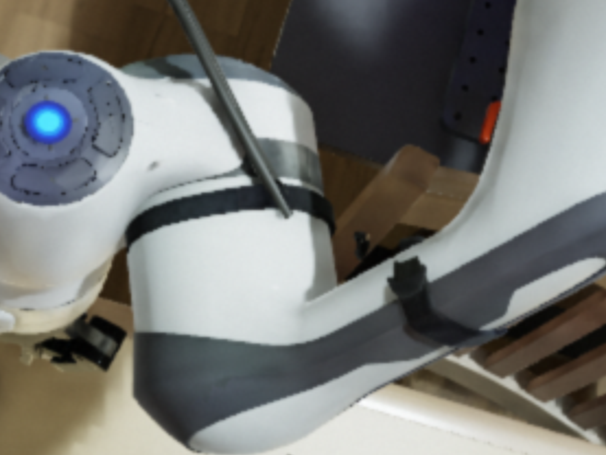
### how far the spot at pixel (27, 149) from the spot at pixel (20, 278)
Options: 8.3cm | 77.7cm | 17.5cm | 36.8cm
8.3cm

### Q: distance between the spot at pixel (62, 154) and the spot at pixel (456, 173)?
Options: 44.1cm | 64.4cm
44.1cm

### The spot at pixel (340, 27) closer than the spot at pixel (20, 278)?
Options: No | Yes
No

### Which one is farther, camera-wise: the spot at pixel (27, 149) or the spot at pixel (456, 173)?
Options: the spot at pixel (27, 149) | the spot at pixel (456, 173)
the spot at pixel (456, 173)

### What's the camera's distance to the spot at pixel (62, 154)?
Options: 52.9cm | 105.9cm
52.9cm

